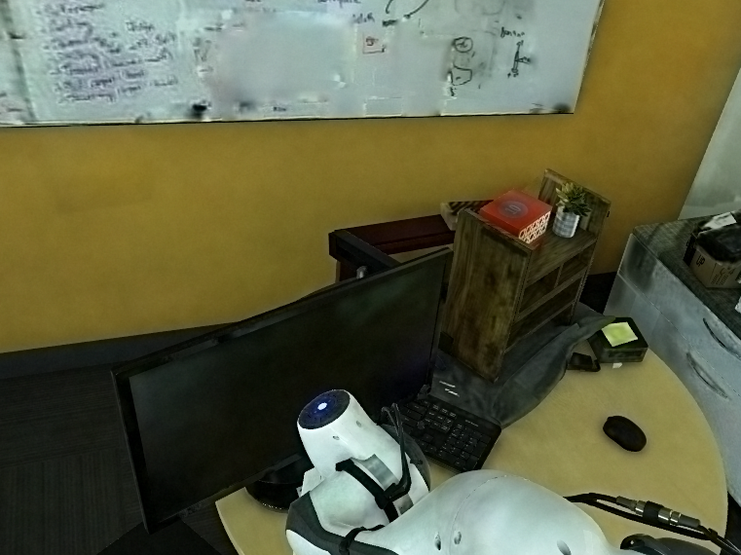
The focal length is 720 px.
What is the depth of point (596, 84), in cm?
243.8
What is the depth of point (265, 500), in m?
1.244
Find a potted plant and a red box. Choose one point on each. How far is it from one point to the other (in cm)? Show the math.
Potted plant: pixel (569, 209), depth ≈ 153.0 cm
Red box: pixel (506, 214), depth ≈ 141.3 cm
Gap across the image ≈ 14.2 cm
Depth gap = 153.0 − 141.3 = 11.7 cm
Total distance = √(gap across the image² + depth gap²) = √(14.2² + 11.7²) = 18.4 cm
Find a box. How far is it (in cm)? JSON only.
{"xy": [732, 247], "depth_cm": 220.3}
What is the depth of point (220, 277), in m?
2.347
